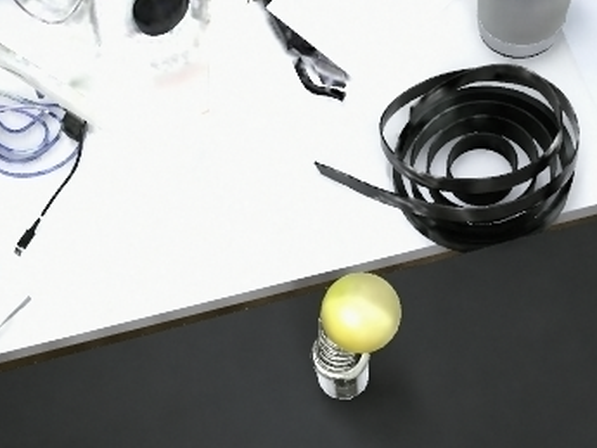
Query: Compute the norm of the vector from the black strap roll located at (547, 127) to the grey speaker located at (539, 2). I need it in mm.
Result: ~134 millimeters.
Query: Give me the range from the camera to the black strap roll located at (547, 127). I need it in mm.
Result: ~1171 millimeters.
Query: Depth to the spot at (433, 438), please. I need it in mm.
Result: ~1009 millimeters.
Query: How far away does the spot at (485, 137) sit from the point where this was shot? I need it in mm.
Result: ~1166 millimeters.
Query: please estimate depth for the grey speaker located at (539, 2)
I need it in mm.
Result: ~1147 millimeters.
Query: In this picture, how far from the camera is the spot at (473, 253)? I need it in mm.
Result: ~1101 millimeters.
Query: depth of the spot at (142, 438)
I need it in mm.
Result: ~1037 millimeters.
